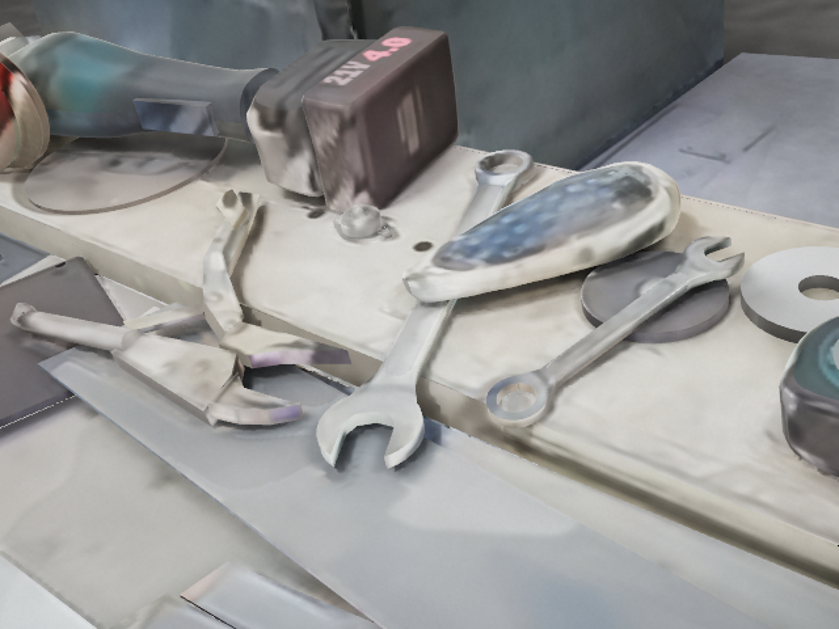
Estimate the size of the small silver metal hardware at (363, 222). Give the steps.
True span ≈ 3.2 cm
Opposite edges: (334, 225), (385, 221)
Span in the image = √((385 - 334)² + (225 - 221)²) = 51 px
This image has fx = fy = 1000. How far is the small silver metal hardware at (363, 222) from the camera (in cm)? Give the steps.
Depth = focal length × true span / span in the image = 1000 × 3.2 / 51 = 62.7 cm
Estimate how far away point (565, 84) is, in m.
2.045
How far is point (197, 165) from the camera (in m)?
0.713
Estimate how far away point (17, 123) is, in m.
0.740
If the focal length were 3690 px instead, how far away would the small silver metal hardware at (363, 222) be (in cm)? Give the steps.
Depth = focal length × true span / span in the image = 3690 × 3.2 / 51 = 231.5 cm
